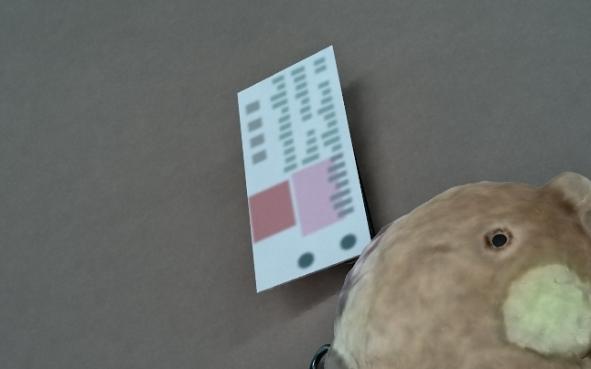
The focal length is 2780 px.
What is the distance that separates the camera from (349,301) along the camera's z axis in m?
0.574

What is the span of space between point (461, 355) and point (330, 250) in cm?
8.8

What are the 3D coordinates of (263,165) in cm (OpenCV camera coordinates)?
(-0.7, -0.4, 65.0)

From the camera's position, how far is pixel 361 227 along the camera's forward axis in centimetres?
63.4

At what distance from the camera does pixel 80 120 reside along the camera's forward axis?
2.406 feet

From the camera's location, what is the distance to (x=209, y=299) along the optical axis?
2.160 feet

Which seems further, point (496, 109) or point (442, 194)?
point (496, 109)

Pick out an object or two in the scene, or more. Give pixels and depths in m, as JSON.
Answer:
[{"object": "brown plush keychain", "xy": [497, 253], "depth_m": 0.556}]

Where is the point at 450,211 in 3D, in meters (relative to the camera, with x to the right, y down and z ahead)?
(0.032, 0.006, 0.570)

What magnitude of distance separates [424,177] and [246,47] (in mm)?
88

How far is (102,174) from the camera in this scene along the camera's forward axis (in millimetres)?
713

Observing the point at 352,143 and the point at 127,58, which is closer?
the point at 352,143

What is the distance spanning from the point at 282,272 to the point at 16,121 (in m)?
0.145

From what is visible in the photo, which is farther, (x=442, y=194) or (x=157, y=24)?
(x=157, y=24)

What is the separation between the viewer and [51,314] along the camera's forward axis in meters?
0.687

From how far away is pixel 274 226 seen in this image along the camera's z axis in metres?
0.638

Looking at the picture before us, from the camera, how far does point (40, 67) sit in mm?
760

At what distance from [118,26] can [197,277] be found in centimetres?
11.0
